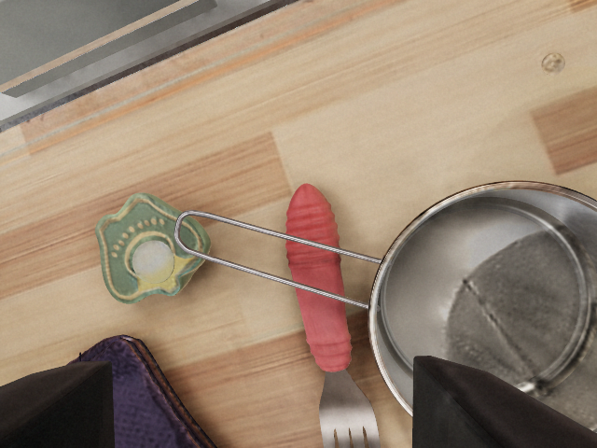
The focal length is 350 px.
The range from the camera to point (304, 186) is 14.6 cm.
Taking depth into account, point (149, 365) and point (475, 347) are 14.5 cm apart.
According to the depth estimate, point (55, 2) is 37.7 cm from the camera.
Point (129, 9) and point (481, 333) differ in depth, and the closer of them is point (481, 333).
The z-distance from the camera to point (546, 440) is 3.8 cm.
